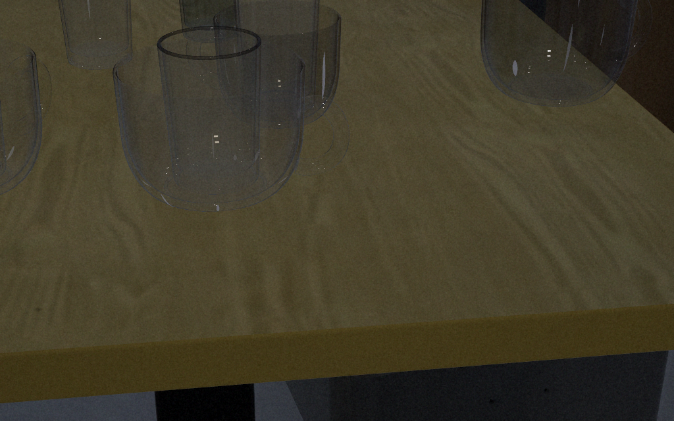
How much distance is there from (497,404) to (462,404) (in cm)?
5.3

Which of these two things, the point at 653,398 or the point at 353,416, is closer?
the point at 353,416

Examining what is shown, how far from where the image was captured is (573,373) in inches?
55.62

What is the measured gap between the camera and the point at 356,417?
1.34 metres

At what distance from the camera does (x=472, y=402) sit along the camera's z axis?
4.526ft

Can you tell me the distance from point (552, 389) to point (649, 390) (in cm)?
15.9

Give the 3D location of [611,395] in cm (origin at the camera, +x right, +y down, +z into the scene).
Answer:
(37.8, 25.4, 145.3)

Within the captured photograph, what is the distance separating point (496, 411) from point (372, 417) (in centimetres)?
17.7

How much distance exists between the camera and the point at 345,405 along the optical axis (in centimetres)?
133.8

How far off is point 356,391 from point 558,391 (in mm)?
290

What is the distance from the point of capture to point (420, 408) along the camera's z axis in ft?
4.45

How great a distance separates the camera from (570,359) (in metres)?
1.40

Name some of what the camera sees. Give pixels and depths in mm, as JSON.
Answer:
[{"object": "clear cup", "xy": [232, 147], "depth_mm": 522}]

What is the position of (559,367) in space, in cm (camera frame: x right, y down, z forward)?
(29.6, 20.8, 140.0)

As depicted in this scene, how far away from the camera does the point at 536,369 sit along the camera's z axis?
1.39m

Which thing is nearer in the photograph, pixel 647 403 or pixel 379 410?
pixel 379 410

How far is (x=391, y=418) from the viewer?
4.427 ft

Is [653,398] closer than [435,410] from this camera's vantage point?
No
